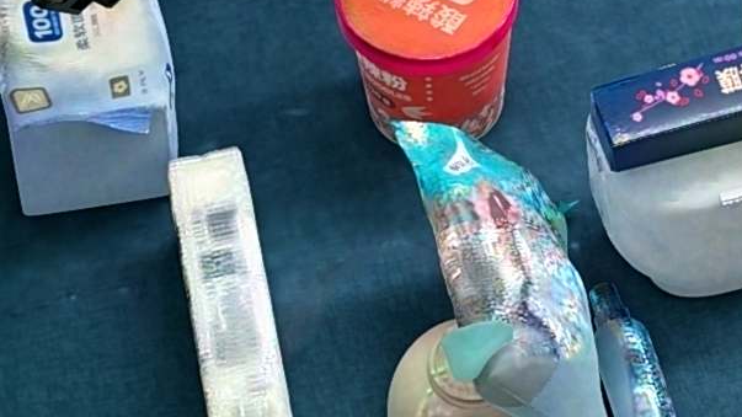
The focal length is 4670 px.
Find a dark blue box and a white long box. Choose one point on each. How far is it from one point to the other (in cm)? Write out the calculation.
Dark blue box: at (681, 91), depth: about 291.2 cm
White long box: at (215, 256), depth: about 293.4 cm
Difference in the image plane: about 31.0 cm
Depth difference = 293.4 - 291.2 = 2.2 cm
Total distance = sqrt(difference in the image plane^2 + depth difference^2) = sqrt(31.0^2 + 2.2^2) = 31.1 cm
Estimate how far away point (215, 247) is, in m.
2.939
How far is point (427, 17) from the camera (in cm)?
300.3
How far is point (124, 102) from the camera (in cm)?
298.8
